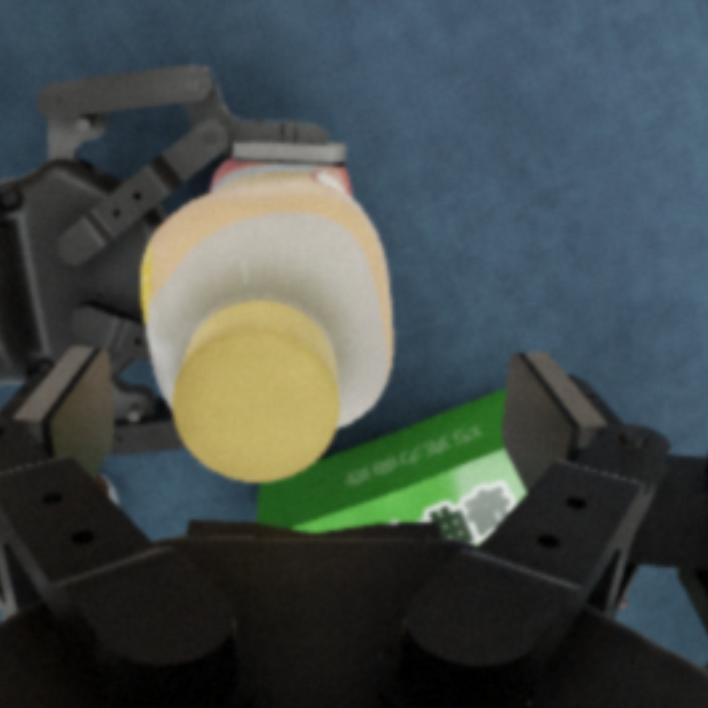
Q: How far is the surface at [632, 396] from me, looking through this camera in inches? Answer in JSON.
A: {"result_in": 15.5}
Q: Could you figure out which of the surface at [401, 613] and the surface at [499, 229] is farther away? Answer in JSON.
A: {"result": "surface at [499, 229]"}
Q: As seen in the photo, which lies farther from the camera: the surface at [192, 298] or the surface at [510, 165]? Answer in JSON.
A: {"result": "surface at [510, 165]"}
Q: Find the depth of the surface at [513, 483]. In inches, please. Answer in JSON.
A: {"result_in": 13.4}
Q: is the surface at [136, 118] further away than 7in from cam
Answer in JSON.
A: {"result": true}
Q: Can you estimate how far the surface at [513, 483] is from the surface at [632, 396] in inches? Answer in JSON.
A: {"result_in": 4.0}
